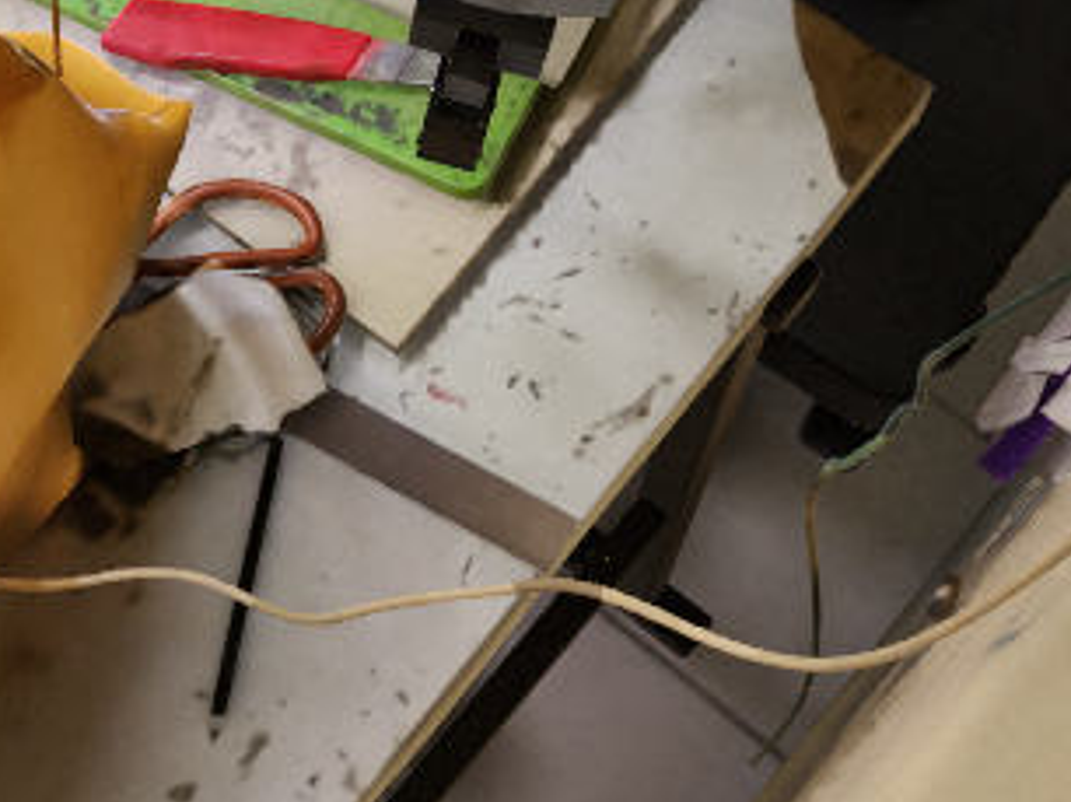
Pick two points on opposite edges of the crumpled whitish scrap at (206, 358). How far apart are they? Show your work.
Real span ≈ 11.4 cm
Edge pixels: (70, 390), (303, 336)
Apparent span = √((303 − 70)² + (390 − 336)²) = 239 px
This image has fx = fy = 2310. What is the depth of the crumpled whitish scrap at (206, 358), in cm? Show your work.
Depth = focal length × real span ÷ apparent span = 2310 × 11.4 ÷ 239 = 110.2 cm
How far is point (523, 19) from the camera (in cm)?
87.5
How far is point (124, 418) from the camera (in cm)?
108.6
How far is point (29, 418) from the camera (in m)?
0.895
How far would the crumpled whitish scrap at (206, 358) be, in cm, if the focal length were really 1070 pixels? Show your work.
Depth = focal length × real span ÷ apparent span = 1070 × 11.4 ÷ 239 = 51.0 cm
